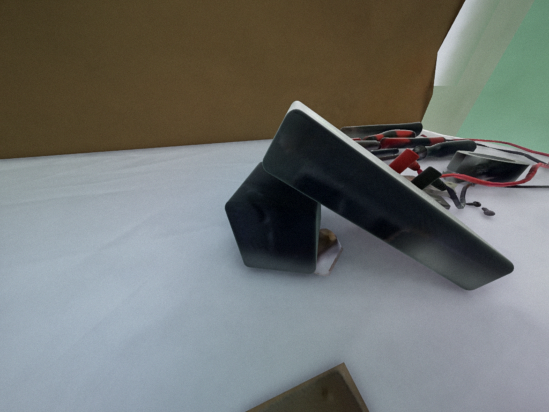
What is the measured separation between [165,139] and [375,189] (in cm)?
35.9

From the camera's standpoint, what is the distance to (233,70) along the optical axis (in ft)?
0.904

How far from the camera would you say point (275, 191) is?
0.272ft

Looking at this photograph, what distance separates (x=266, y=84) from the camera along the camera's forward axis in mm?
298

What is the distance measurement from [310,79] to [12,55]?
1.362ft

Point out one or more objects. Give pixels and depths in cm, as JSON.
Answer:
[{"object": "black pentagonal block", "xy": [272, 225], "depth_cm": 7.5}, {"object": "red test plug", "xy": [403, 163], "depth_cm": 11.0}, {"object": "black test plug", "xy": [430, 175], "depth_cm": 11.4}, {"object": "black multimeter", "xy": [310, 169], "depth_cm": 5.9}]

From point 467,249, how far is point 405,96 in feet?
1.509

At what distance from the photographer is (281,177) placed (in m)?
0.061

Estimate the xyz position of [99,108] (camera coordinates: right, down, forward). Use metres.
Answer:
(-0.273, -0.153, 0.259)

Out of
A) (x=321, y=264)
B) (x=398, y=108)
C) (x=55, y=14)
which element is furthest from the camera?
(x=398, y=108)

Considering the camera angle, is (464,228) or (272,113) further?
(272,113)

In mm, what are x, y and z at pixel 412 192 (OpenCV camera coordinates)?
(51, -5, 62)

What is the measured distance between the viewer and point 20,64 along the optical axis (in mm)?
218

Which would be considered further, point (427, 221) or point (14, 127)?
point (14, 127)

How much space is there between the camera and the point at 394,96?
0.370 m

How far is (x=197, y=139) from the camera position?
31.8 cm

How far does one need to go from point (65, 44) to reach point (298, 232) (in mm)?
389

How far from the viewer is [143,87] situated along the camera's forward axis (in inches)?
10.22
